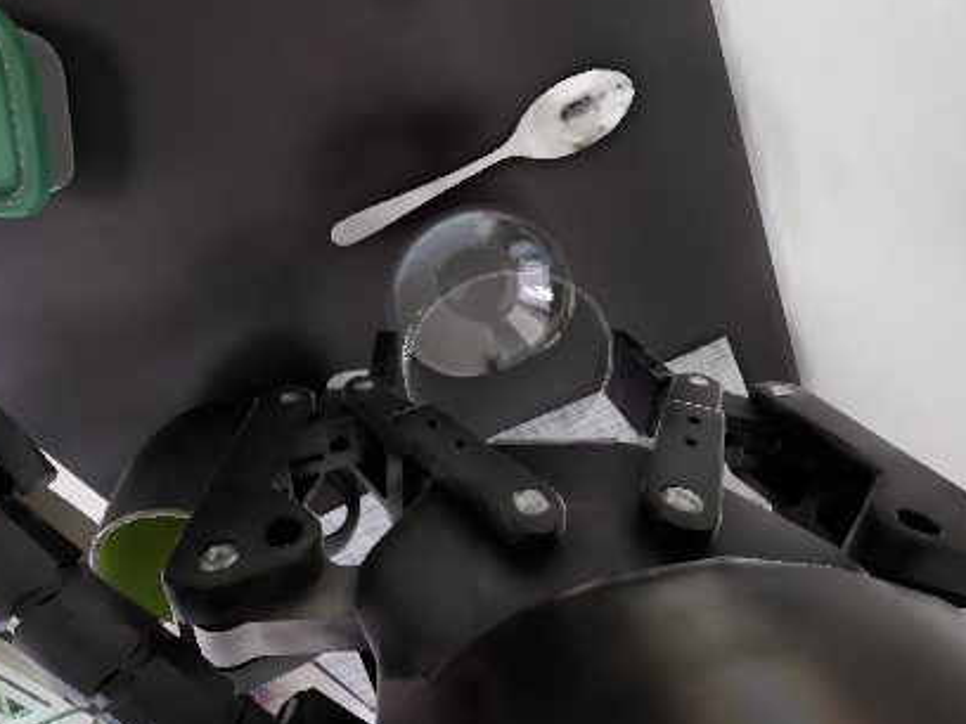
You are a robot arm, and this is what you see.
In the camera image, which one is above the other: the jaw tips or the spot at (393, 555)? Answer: The jaw tips
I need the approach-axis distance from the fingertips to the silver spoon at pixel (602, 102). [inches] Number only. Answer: 4.0
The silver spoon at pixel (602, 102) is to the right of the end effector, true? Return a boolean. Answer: True
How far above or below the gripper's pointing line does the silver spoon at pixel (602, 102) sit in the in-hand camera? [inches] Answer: 3.5 up
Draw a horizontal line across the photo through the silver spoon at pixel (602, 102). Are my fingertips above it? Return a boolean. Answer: False
